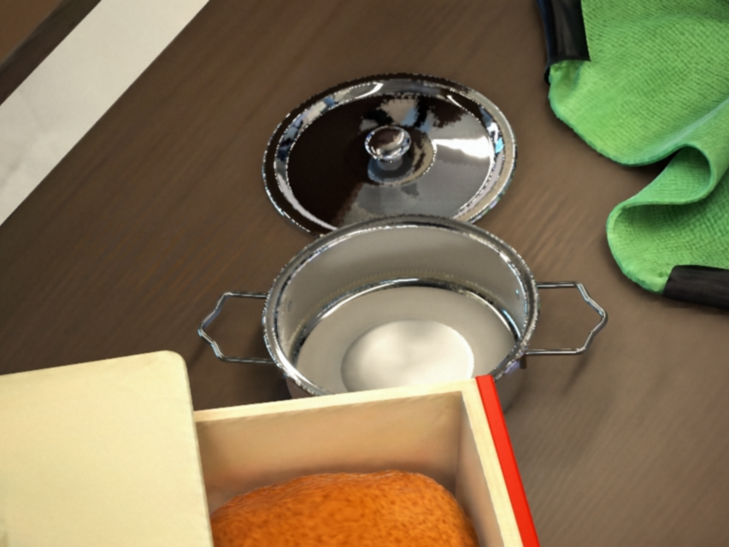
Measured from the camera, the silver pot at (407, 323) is 1.21 metres away.
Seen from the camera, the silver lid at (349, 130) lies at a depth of 1.29 metres.
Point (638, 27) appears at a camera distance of 1.31 metres.
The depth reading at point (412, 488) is 1.07 metres.
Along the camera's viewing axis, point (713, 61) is 1.30 metres out.
